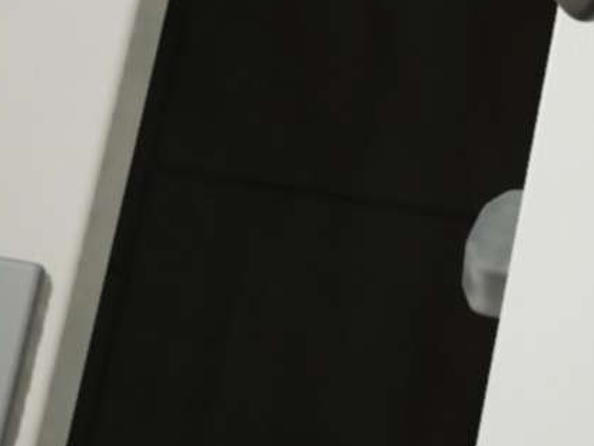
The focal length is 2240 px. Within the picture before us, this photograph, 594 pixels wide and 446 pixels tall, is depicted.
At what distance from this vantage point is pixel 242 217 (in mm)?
954

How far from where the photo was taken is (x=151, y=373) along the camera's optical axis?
0.94 metres

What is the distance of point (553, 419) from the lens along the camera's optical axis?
0.35m

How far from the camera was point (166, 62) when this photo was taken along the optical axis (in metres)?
0.98

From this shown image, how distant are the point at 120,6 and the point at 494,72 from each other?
453 millimetres

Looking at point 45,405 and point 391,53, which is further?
point 391,53

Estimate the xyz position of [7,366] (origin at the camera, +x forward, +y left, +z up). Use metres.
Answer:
(0.493, 0.063, -0.032)

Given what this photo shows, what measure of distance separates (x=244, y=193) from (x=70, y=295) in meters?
0.46

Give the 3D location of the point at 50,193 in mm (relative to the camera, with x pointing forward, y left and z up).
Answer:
(508, 56, 7)

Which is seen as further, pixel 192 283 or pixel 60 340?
pixel 192 283

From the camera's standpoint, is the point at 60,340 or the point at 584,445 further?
the point at 60,340

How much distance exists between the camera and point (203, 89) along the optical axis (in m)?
0.97

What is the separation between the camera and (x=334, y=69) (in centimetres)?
96.4

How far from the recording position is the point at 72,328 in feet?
1.66

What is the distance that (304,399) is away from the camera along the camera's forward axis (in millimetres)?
930

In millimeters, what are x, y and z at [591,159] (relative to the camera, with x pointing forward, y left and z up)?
(362, -48, 10)

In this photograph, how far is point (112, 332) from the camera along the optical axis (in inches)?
37.44

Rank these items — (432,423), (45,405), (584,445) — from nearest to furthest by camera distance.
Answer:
(584,445)
(45,405)
(432,423)

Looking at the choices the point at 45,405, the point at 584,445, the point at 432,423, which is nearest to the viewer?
the point at 584,445

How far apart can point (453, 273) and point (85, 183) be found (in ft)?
1.45

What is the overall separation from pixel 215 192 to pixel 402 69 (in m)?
0.10

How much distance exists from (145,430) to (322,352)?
3.20 inches

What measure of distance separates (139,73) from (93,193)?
35mm
